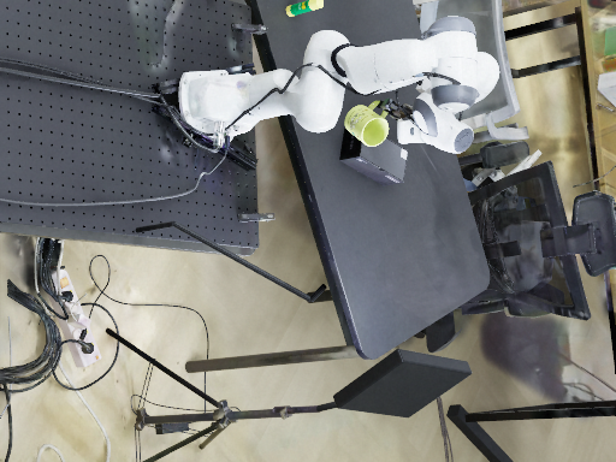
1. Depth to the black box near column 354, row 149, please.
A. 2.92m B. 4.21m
B.
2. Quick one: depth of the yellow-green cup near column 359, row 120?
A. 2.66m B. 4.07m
B.
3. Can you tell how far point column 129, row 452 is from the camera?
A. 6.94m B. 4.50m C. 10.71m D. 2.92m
B.
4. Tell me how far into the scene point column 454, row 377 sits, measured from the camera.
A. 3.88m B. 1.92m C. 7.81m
A.
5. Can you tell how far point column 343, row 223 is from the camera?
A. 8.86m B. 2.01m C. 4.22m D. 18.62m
C.
